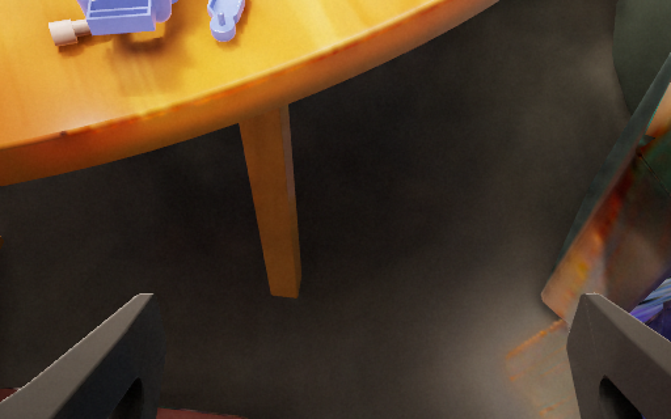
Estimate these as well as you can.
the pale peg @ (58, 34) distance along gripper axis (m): 0.173
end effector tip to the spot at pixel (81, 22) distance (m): 0.213
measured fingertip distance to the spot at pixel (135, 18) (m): 0.179
